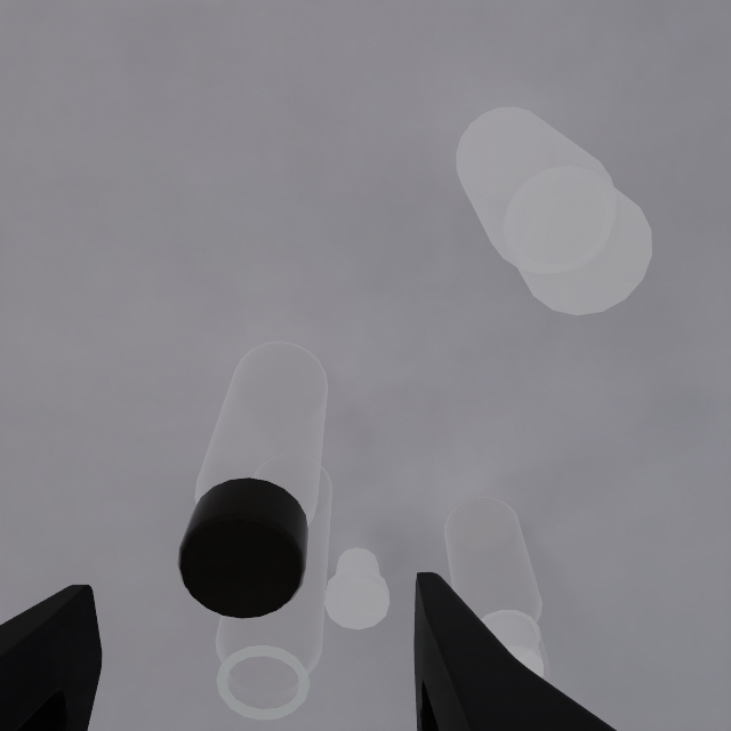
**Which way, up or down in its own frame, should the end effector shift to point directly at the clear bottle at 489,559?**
In the end effector's frame, pointing straight at the clear bottle at 489,559 requires the gripper to move down.

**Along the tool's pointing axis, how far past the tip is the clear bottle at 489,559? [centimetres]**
In the pointing direction, the distance still to close between the jaws and the clear bottle at 489,559 is 5.2 cm.

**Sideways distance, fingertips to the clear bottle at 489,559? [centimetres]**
The side-to-side move that centers the gripper on the clear bottle at 489,559 is 4.2 cm right.

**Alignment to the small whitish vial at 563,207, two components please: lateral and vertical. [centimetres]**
You point straight at the small whitish vial at 563,207 after moving 4.0 cm right and 5.7 cm up.

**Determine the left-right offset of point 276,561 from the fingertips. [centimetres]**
Measured left/right from the fingertips, point 276,561 sits 0.2 cm right.

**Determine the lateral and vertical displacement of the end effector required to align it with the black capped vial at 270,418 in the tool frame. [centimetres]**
The alignment correction needed for the black capped vial at 270,418 in the gripper's own frame is 0.1 cm left and 1.2 cm up.

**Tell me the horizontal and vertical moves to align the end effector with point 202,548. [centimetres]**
In the plane perpendicular to the gripper's axis, the tool must move to align with point 202,548 by 0.9 cm left and 0.5 cm up.

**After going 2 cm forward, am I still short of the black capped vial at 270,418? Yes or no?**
Yes

